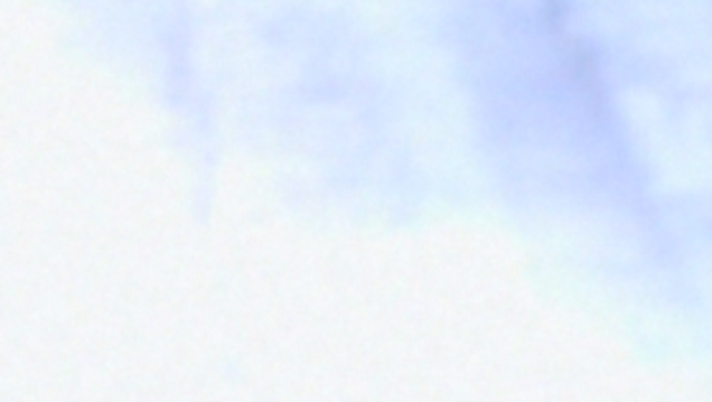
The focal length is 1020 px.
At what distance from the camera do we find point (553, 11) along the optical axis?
323mm

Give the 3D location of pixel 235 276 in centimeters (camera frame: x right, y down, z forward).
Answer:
(-3.1, 1.9, 25.6)

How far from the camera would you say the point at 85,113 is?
0.28 meters

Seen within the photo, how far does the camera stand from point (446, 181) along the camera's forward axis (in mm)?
280

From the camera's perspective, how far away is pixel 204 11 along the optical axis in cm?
31.2

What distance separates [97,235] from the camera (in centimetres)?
26.0

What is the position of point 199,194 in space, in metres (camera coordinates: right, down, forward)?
(-0.042, -0.002, 0.270)

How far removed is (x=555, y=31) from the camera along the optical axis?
0.32 m

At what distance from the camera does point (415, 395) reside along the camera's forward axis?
241 mm

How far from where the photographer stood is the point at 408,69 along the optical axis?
30.4 centimetres

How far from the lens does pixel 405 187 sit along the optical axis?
0.28 meters
